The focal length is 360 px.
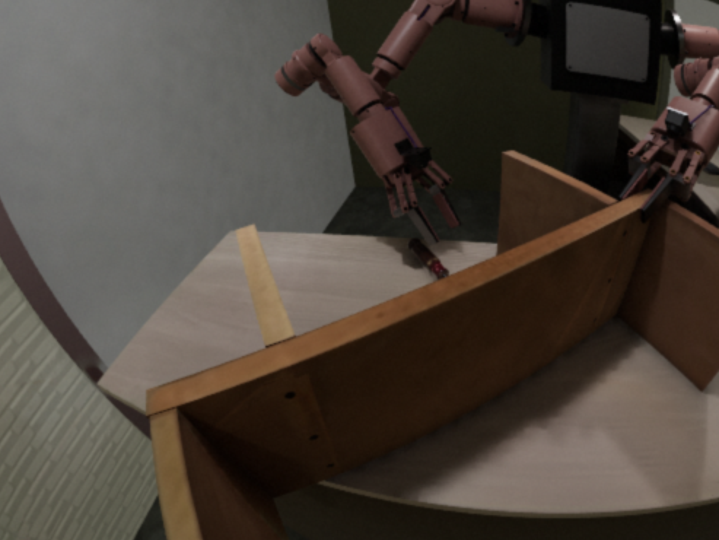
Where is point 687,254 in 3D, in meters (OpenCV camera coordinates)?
(0.349, -0.015, 0.267)

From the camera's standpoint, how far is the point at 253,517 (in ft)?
0.67

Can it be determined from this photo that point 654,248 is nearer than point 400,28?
Yes

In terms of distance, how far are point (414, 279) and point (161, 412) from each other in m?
0.40

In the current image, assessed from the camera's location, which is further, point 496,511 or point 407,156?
point 407,156

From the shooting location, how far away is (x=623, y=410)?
29.1cm

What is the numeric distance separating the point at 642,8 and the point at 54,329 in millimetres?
1882

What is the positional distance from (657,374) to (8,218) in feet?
4.84

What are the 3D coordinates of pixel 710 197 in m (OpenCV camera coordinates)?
(0.909, -0.184, 0.591)

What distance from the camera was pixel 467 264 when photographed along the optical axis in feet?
1.74

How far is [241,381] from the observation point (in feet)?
0.63

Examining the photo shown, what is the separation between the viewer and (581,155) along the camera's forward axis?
786mm

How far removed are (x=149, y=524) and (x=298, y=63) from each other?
1.84 m

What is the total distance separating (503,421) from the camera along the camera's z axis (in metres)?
0.32

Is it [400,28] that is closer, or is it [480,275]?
[480,275]

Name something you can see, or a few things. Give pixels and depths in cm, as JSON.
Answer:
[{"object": "screwdriver", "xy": [422, 251], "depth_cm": 53.4}]

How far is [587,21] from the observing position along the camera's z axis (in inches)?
21.85

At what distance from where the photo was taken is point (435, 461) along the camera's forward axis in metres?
0.30
